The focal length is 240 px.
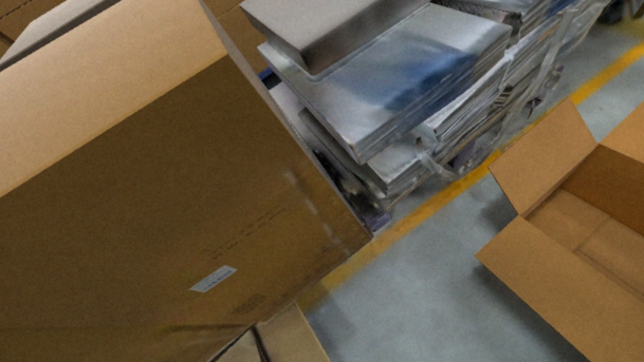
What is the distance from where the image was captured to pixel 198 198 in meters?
0.347

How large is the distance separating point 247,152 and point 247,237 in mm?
192

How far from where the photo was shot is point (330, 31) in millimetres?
581

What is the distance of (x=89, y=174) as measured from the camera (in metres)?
0.269

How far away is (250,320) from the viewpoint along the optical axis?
711 mm

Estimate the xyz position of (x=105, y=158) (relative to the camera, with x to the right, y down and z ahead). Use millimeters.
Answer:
(-209, -21, 265)

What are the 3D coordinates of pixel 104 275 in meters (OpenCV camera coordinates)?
(-0.292, 0.132, 0.364)

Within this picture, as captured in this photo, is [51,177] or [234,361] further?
[234,361]

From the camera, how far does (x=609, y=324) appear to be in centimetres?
40.1

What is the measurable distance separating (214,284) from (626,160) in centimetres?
105.5

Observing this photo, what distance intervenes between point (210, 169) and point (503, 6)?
72.8 centimetres

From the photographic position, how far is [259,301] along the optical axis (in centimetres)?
65.9

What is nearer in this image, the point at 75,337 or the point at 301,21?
the point at 75,337

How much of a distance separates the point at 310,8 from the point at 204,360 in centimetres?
111.1

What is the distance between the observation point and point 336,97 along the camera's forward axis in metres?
0.592

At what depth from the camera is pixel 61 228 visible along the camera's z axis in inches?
11.56

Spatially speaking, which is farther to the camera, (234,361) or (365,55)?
(234,361)
